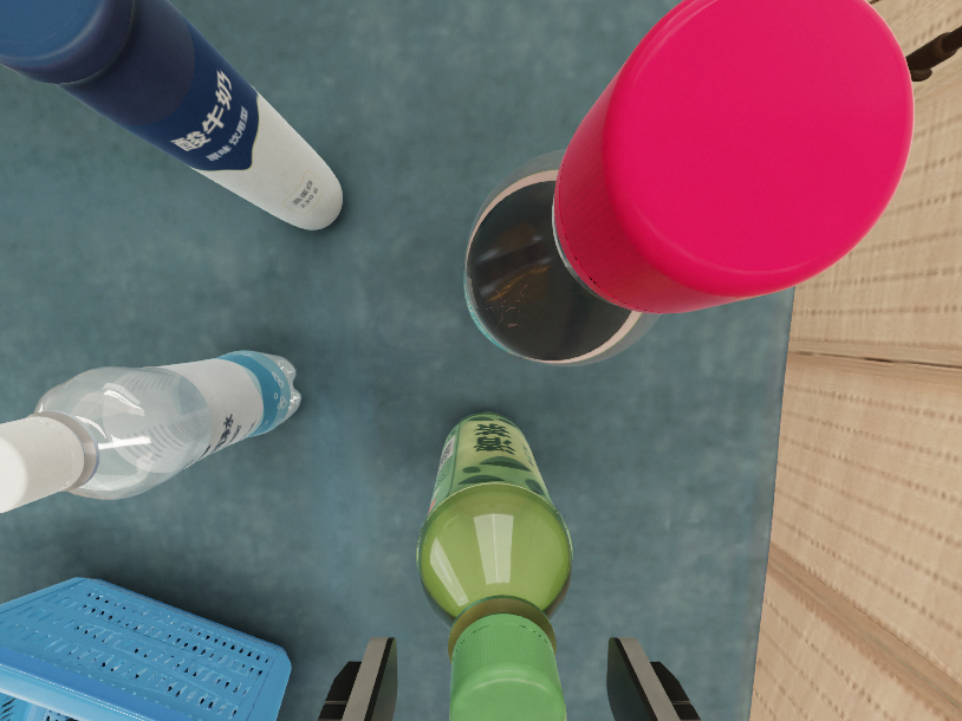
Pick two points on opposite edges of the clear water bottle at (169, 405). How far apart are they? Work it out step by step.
Real size ≈ 12.5 cm
Endpoints: (81, 447), (277, 355)
Apparent size = √((277 - 81)² + (447 - 355)²) = 217 px
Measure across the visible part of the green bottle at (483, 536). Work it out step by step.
Real size ≈ 6.1 cm
Endpoints: (418, 540), (568, 531)
Apparent size = √((568 - 418)² + (540 - 531)²) = 150 px
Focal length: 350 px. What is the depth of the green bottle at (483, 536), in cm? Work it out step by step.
Distance from the camera = focal length · real size / apparent size = 350 · 6.1 / 150 = 14.2 cm
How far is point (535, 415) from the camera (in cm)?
28.6
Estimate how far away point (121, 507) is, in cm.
29.6
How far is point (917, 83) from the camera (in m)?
0.658
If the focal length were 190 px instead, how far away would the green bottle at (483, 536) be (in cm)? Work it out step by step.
Distance from the camera = focal length · real size / apparent size = 190 · 6.1 / 150 = 7.7 cm
